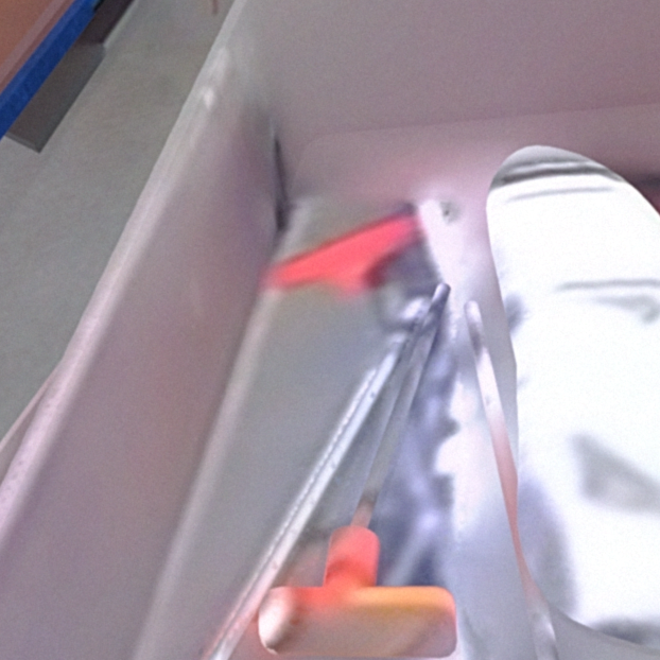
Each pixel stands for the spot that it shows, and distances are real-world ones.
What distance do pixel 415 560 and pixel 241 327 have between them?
12.6 cm

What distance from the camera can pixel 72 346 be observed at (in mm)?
214

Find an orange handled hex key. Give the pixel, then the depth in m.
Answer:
(350, 580), 0.213 m

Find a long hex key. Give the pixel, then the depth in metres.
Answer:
(254, 600), 0.228 metres

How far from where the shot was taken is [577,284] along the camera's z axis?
0.27 meters

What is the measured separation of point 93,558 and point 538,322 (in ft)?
0.56

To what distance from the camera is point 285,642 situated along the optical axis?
0.677ft

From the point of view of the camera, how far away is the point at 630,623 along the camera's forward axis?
0.20m

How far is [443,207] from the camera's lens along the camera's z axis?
0.34 metres

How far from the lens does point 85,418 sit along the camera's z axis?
209 millimetres

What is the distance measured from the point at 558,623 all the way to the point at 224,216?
0.19 meters

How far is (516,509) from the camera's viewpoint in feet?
0.74

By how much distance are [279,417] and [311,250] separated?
0.09 meters

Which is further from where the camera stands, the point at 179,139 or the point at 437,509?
the point at 179,139

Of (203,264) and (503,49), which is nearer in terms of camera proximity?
(203,264)

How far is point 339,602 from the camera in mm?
207

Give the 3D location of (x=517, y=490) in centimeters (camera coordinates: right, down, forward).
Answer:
(5.8, 5.0, 23.0)

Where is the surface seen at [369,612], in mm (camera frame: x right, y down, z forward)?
(11, 80, 203)

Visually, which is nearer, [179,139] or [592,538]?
[592,538]
